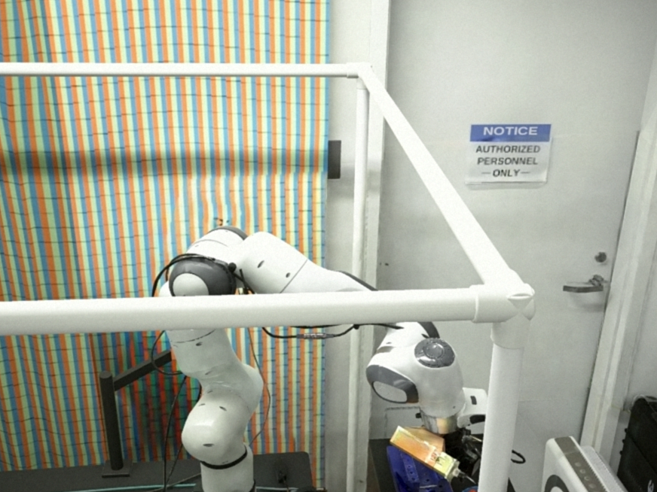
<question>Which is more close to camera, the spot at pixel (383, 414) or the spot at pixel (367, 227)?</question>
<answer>spot at pixel (367, 227)</answer>
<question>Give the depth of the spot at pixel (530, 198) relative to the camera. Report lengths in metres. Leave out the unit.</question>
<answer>2.59</answer>
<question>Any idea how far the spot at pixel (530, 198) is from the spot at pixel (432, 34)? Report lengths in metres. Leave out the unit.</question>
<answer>0.66</answer>
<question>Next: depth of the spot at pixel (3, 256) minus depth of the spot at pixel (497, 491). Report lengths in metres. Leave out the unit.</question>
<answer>1.46</answer>
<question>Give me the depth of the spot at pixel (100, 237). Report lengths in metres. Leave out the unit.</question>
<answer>2.33</answer>
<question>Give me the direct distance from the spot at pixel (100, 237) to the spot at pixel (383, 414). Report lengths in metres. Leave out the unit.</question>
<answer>1.26</answer>
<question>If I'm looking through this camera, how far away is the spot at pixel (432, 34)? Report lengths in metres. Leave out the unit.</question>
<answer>2.34</answer>
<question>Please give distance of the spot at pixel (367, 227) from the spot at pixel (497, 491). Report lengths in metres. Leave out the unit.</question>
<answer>1.59</answer>
